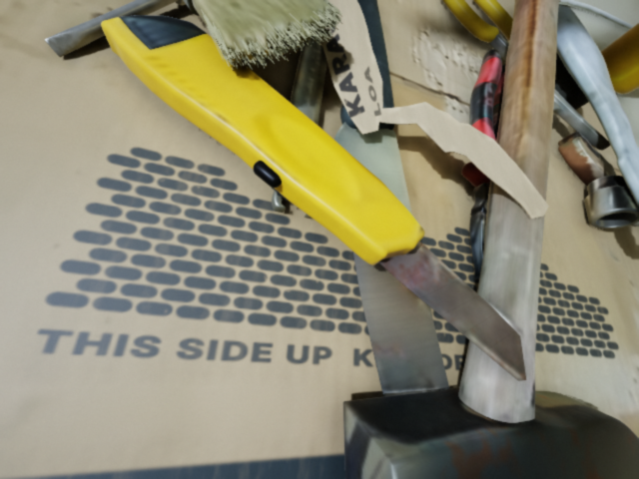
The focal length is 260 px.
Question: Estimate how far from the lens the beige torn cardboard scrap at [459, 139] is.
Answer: 138mm

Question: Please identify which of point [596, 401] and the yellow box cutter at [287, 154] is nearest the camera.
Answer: the yellow box cutter at [287, 154]

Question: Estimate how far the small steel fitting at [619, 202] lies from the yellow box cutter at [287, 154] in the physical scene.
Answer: 241mm

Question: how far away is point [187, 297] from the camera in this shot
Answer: 101mm

